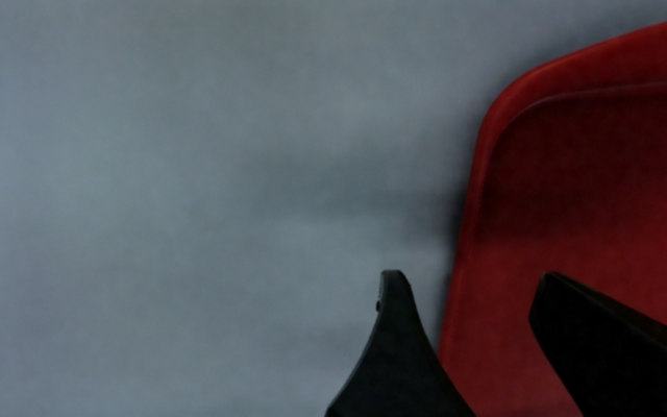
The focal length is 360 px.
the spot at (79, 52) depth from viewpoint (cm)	10.3
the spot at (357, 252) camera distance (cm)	15.0
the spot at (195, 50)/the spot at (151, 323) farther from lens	spot at (151, 323)
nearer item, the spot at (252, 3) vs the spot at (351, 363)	spot at (252, 3)
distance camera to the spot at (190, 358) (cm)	15.4
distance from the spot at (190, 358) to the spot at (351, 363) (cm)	7.5
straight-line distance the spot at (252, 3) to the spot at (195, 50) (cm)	2.2
